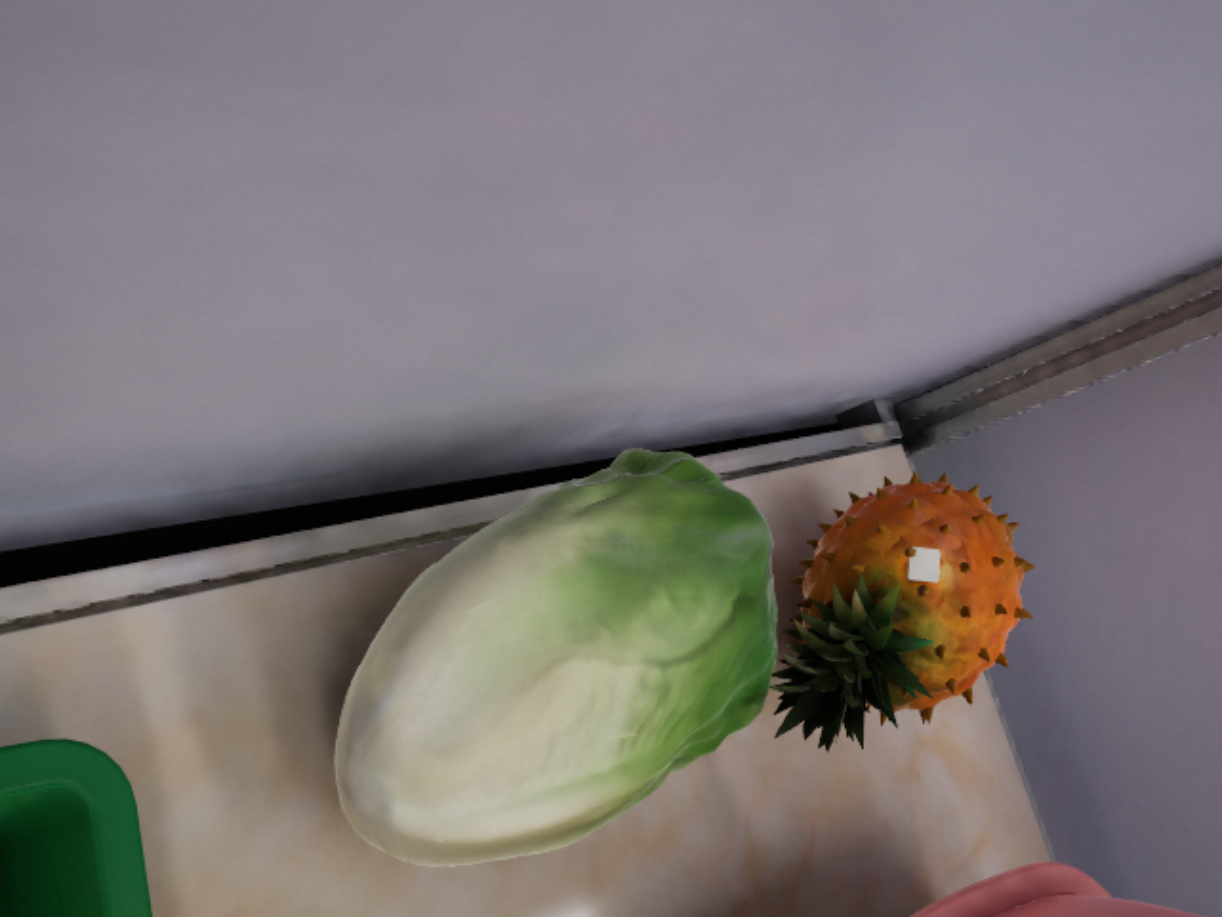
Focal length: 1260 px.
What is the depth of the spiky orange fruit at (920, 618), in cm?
53.8
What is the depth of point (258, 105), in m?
0.191
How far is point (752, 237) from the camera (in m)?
0.340
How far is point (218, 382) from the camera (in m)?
0.323
